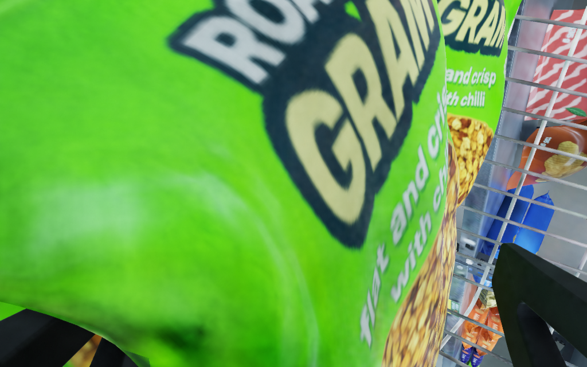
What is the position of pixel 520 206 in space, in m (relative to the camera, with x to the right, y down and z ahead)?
(0.520, 0.052, 1.039)

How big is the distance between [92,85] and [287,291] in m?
0.041

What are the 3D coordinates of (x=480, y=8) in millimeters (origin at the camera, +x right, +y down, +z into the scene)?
(99, -93, 239)

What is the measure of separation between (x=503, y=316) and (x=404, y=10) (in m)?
0.077

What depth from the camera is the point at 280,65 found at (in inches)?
2.86

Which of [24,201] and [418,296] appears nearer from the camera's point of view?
[24,201]

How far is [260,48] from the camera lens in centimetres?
7.2

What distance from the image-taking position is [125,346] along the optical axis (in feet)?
0.227

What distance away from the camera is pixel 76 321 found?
0.217 feet

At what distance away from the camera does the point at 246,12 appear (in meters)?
0.073

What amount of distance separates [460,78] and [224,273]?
22.1cm

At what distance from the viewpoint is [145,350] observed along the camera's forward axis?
6.9cm

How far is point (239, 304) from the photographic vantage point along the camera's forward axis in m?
0.068

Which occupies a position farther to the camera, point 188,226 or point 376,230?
point 376,230

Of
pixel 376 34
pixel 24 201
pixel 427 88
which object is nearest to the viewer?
pixel 24 201

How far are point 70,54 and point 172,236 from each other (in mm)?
31

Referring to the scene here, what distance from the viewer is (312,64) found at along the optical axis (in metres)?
0.076
